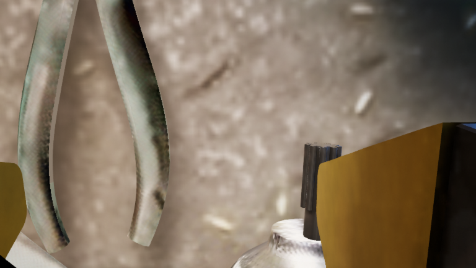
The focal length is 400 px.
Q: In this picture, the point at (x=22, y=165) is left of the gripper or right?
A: Should be left.
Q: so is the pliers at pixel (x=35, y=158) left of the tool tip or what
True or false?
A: True
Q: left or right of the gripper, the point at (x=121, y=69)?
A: My answer: left.
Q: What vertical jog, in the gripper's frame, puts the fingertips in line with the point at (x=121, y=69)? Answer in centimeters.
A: Move the gripper 2.3 cm up.
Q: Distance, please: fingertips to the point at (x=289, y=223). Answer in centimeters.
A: Around 5.6 cm, I'd say.
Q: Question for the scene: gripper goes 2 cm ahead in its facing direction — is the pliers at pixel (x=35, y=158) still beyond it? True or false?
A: True
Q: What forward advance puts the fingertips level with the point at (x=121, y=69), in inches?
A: Around 1.8 in to go.
